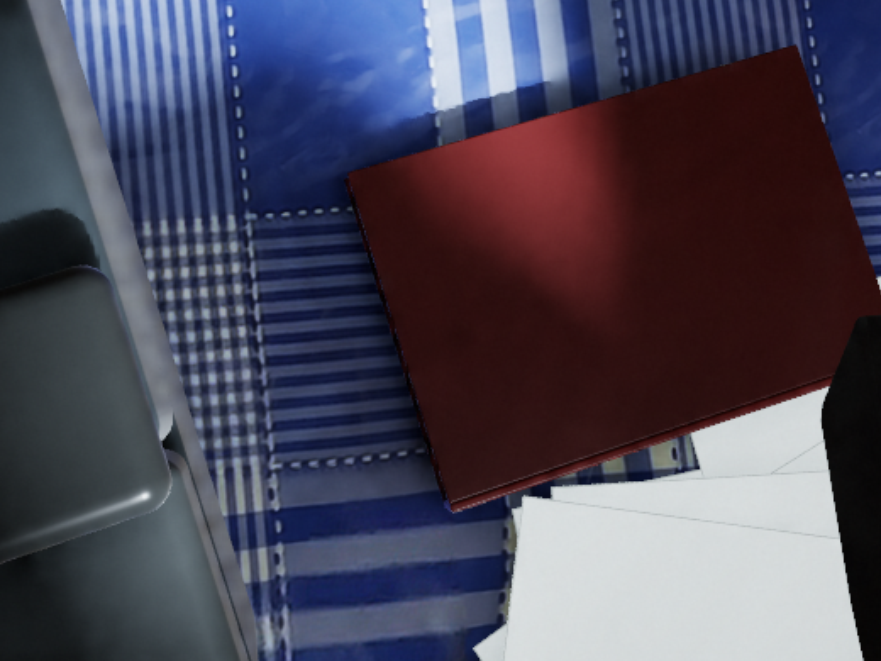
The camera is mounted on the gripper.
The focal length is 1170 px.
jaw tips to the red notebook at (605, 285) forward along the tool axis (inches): 7.1
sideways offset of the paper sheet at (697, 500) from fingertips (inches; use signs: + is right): +3.9
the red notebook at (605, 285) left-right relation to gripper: right
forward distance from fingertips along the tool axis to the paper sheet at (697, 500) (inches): 5.4
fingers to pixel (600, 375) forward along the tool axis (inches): 6.2
